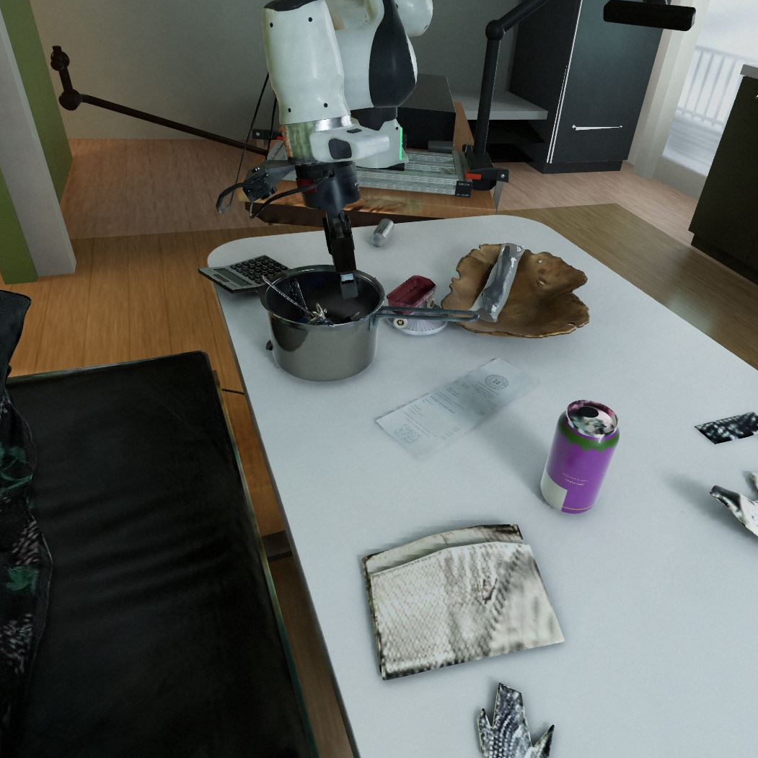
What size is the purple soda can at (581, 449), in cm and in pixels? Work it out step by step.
Actual span ~ 12.9 cm
Edge pixels: (561, 511), (597, 402)
Span in pixels = sqrt((597 - 561)**2 + (511 - 402)**2) = 115 px
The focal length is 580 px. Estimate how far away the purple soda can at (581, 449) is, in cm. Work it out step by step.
Depth = focal length * actual span / span in pixels = 580 * 12.9 / 115 = 65.1 cm
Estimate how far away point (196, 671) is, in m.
0.69
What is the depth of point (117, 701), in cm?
65.5
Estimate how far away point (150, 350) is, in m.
2.06
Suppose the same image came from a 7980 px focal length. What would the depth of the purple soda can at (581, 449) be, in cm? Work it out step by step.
Depth = focal length * actual span / span in pixels = 7980 * 12.9 / 115 = 895.1 cm
